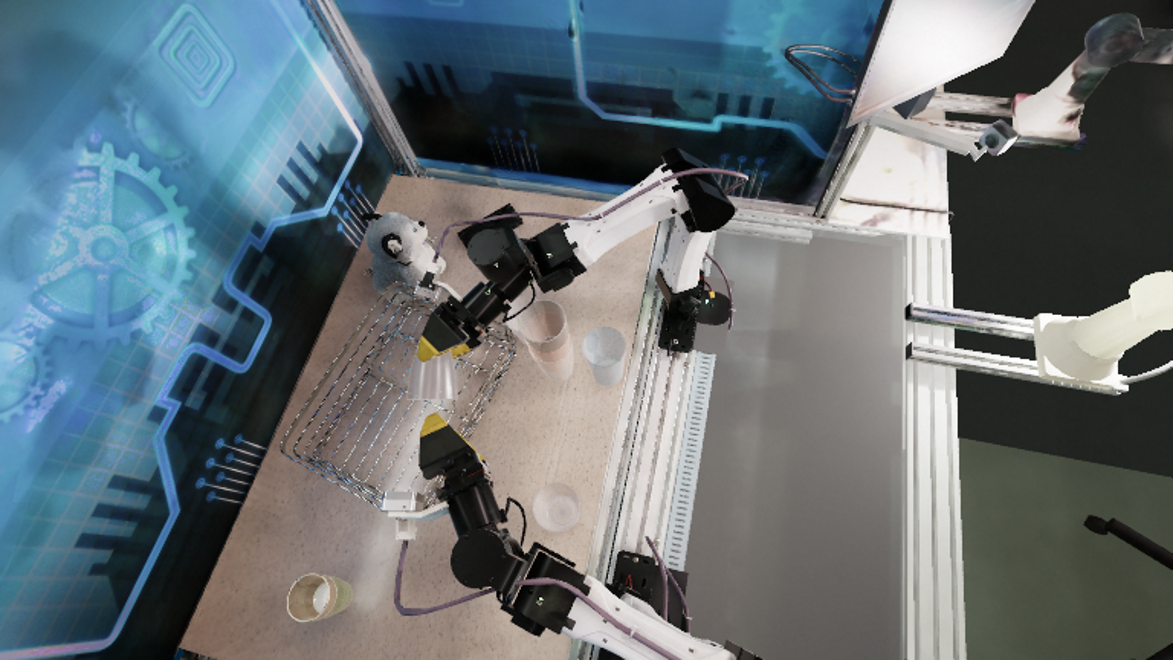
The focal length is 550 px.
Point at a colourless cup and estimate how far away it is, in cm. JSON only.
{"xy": [440, 368], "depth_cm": 80.6}
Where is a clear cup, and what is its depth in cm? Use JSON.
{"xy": [549, 335], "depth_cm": 107.8}
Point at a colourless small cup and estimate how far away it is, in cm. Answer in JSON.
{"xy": [565, 501], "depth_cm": 104.6}
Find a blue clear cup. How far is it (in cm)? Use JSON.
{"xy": [599, 347], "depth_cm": 111.6}
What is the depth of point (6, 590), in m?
0.73
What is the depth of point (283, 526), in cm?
108.1
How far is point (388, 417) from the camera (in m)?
1.13
